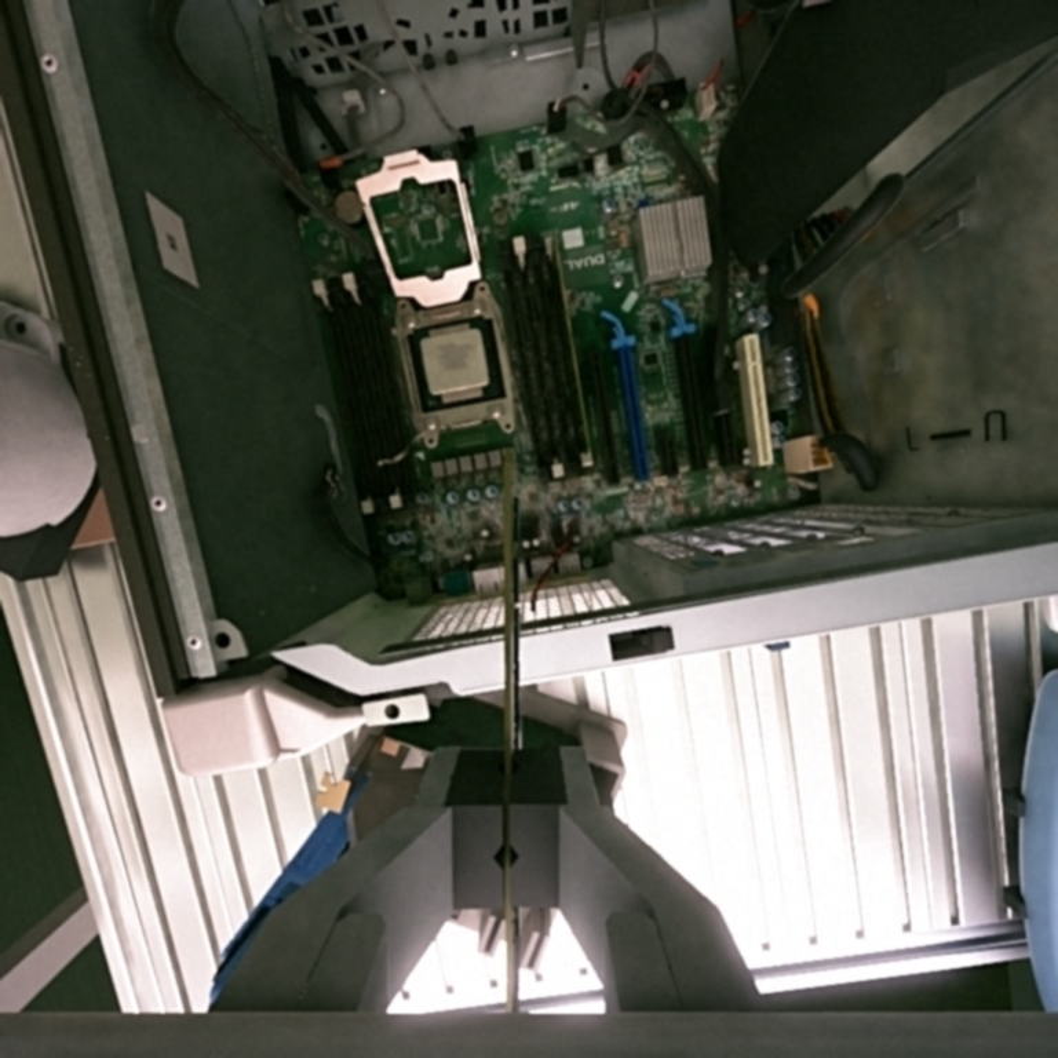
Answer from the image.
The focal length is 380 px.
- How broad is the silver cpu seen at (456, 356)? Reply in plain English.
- To grasp the silver cpu seen at (456, 356), the gripper must open about 4.5cm.
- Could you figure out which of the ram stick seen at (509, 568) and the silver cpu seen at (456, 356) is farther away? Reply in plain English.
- Of the ram stick seen at (509, 568) and the silver cpu seen at (456, 356), the one farther from the camera is the silver cpu.
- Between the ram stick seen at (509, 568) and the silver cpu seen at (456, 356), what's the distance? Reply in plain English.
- A string stretched from the ram stick seen at (509, 568) to the silver cpu seen at (456, 356) would measure 23.3cm.
